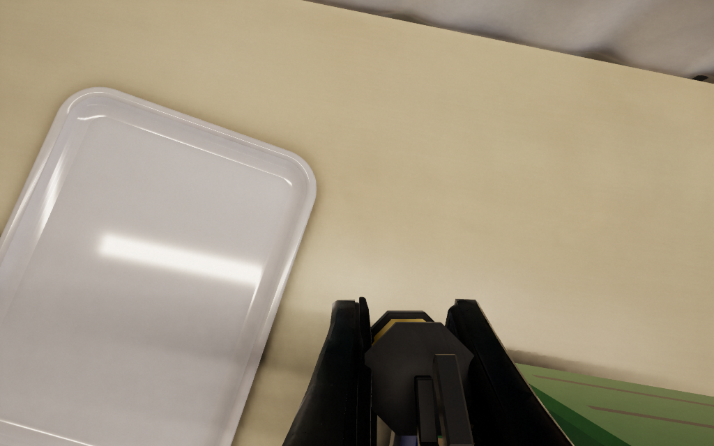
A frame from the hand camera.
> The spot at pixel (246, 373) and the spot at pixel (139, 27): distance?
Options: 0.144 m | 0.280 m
0.280 m
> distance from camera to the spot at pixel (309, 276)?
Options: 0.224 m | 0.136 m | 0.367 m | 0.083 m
0.367 m
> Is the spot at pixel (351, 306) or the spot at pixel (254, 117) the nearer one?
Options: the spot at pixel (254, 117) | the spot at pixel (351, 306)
the spot at pixel (351, 306)
